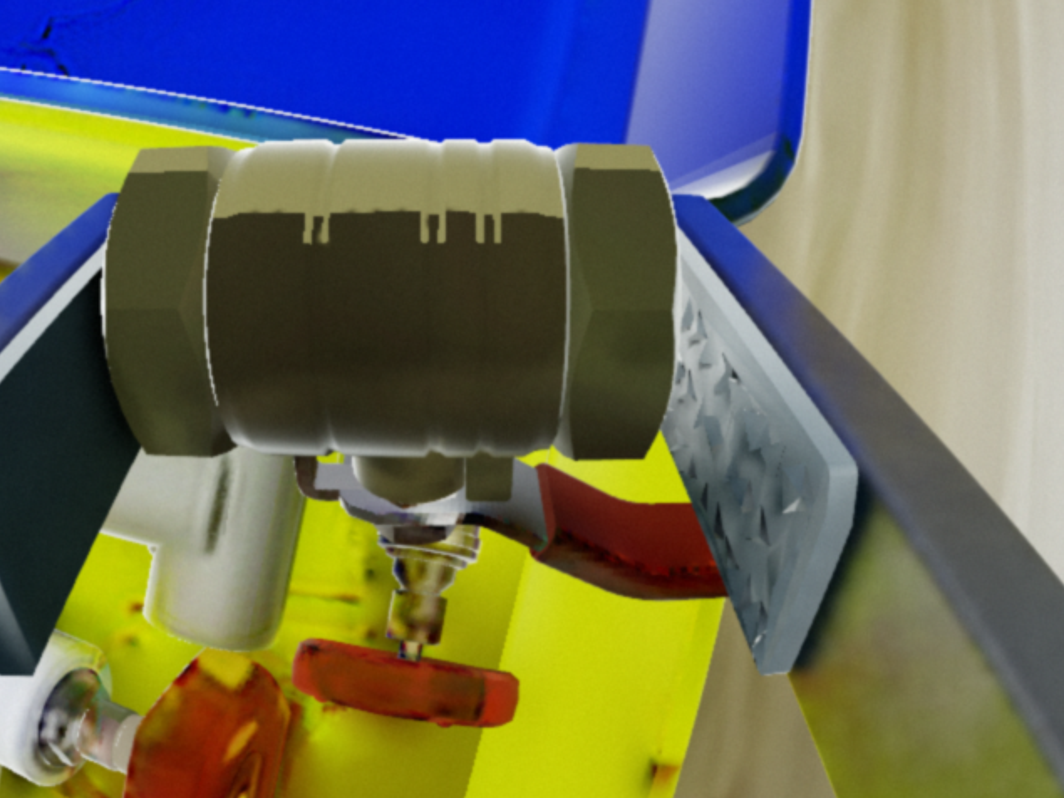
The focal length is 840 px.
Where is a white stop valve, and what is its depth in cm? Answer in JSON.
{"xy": [188, 792], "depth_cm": 13.6}
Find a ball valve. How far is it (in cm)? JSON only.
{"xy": [510, 327], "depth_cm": 6.7}
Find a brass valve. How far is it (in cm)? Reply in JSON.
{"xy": [335, 673], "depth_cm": 15.0}
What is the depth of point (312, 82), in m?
0.23
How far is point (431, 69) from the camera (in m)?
0.23
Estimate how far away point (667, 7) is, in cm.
20.9
